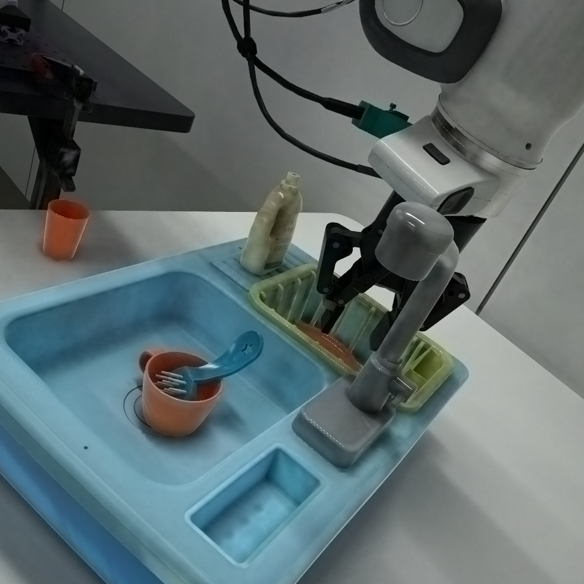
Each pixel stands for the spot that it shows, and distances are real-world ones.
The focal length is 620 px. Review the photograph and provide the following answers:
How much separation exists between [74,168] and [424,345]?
0.474 m

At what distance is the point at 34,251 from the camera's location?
2.180ft

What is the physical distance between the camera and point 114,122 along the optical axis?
0.806 m

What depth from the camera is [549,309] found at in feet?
3.035

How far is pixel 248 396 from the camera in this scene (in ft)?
1.752

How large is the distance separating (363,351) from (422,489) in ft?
0.498

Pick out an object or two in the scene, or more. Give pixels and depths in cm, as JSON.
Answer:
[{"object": "blue toy utensil", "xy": [236, 360], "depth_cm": 48.0}, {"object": "orange cup", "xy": [64, 239], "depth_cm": 65.3}, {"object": "yellow green basket", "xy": [338, 367], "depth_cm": 51.1}, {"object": "grey toy faucet", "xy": [428, 260], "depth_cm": 29.3}, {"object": "cream toy", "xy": [283, 203], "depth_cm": 56.6}]

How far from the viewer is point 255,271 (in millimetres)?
586

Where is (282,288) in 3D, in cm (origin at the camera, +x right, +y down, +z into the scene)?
(-0.9, -0.4, 58.8)

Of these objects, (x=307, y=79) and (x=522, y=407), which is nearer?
(x=522, y=407)

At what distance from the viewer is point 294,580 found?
333mm

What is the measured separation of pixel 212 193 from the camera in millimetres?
1433

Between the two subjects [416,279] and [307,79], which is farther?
[307,79]

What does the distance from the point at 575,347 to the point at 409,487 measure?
0.457 meters

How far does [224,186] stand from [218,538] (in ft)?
3.626

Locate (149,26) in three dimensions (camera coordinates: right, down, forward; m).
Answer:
(-0.345, -0.643, 1.533)

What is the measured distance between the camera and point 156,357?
1.545ft

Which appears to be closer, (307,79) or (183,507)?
(183,507)
